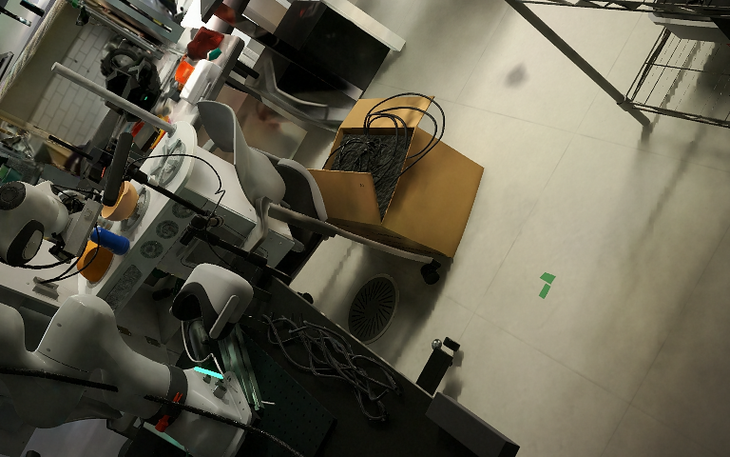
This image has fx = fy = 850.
Operator: Tell me the distance from the camera to the spot at pixel (7, 327). Answer in centimeters. Say it as you would aloud.
Robot: one hundred forty-six centimetres
Operator: Of the two, the chair located at (223, 128) and the spot at pixel (213, 314), which is closest to the camera?
Robot: the spot at pixel (213, 314)
Operator: Is the spot at pixel (481, 414) less than 500 centimetres out from the lens? Reply YES or NO.
Robot: YES
Operator: Which one is farther, camera-wise: the spot at pixel (457, 413) or the spot at pixel (506, 429)?
Robot: the spot at pixel (506, 429)
Operator: From the camera, how far is the spot at pixel (202, 412) (centimeters)? Say it as you would aloud.
Robot: one hundred sixty-two centimetres
Operator: need distance the chair located at (223, 128) to the spot at pixel (506, 429)
Answer in centimeters. Say it as you would aloud.
Robot: one hundred twenty centimetres
Operator: Check: the spot at pixel (596, 420) nearer than 400 centimetres to camera? Reply YES or NO.
Robot: YES
